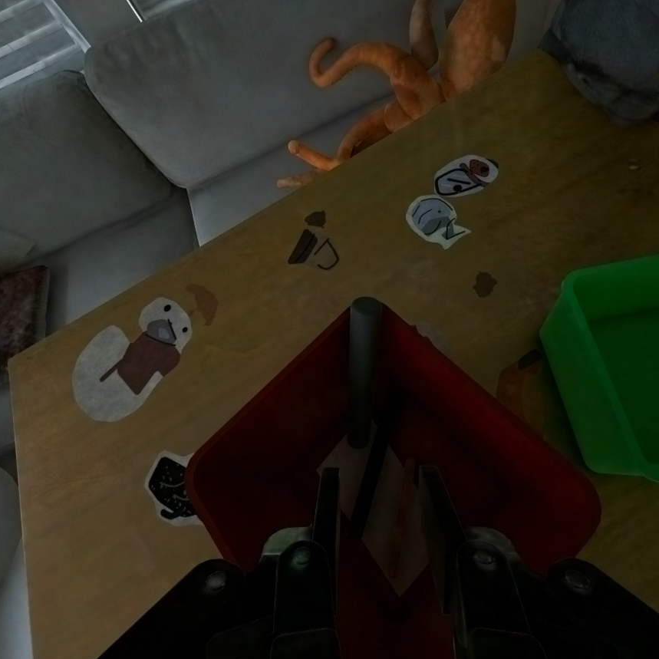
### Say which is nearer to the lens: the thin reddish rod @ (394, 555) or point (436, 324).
the thin reddish rod @ (394, 555)

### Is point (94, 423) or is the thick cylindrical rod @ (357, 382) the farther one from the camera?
point (94, 423)

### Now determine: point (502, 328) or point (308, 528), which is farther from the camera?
point (502, 328)

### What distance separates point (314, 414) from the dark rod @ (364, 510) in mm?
65 mm

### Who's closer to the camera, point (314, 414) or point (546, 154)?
point (314, 414)

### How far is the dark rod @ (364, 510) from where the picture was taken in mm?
233 mm

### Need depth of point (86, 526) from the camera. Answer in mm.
293 mm

